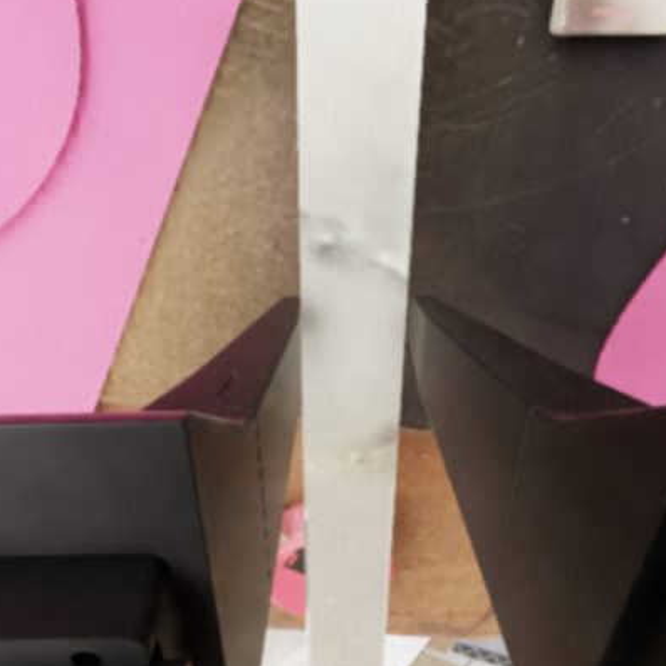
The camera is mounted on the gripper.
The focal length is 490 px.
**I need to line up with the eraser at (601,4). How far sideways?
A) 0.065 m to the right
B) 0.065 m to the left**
A

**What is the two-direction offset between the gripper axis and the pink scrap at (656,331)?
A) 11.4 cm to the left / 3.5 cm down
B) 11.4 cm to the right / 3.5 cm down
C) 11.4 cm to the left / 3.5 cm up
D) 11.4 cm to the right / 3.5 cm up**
B

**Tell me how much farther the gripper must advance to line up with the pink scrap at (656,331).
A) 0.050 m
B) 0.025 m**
A

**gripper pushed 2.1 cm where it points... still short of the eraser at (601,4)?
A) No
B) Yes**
B

